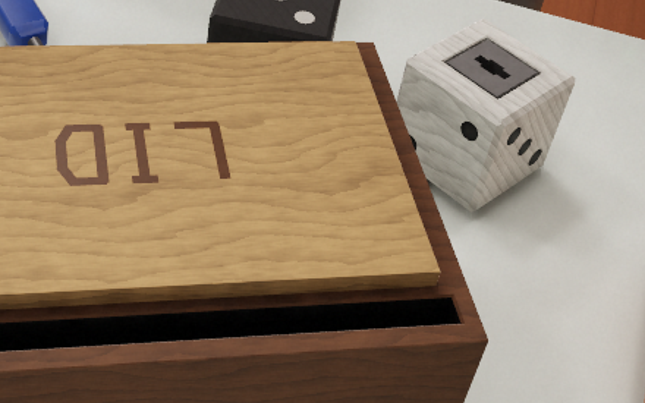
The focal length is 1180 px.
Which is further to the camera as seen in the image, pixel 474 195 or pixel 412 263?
pixel 474 195

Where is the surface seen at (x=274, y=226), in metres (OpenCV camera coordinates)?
(-0.013, 0.007, 0.319)

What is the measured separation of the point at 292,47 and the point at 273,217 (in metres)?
0.08

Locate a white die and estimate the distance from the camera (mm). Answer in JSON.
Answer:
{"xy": [494, 148], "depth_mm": 441}

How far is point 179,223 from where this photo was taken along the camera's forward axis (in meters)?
0.31

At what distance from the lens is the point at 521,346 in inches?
16.65

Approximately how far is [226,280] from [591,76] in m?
0.29

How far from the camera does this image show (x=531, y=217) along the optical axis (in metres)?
0.47

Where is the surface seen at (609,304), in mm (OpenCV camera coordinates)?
(105, 38, 444)

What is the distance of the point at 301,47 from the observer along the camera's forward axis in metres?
0.38

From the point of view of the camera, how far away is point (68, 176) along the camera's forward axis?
0.32m

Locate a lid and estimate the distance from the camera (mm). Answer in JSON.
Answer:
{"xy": [326, 191], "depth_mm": 332}

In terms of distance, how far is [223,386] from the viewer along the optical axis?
0.988ft

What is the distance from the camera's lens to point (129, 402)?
298mm

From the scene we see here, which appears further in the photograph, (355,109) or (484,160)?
(484,160)

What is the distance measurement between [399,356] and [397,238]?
0.111 ft

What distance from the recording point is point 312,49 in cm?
37.7

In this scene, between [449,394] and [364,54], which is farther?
[364,54]

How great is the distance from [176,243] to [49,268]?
3.4 cm
